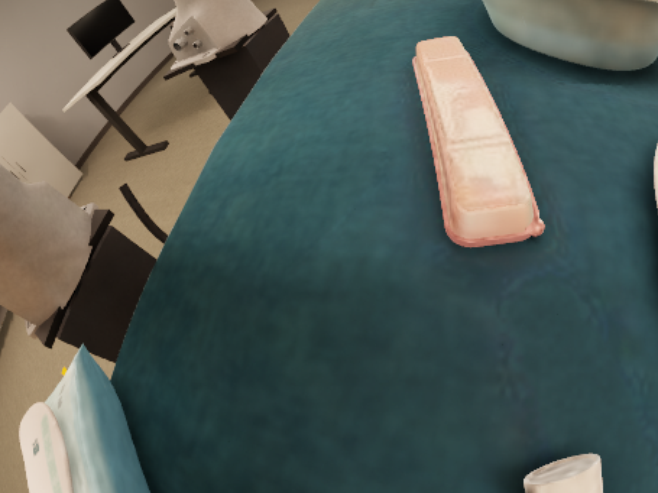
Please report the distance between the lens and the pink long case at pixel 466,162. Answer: 15 centimeters
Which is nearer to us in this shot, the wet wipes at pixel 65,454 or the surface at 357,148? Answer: The wet wipes at pixel 65,454
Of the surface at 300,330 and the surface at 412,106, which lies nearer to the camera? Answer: The surface at 300,330
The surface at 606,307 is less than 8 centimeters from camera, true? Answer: No
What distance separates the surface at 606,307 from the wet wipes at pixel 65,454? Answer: 28 centimeters
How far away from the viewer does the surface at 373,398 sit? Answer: 13 centimeters
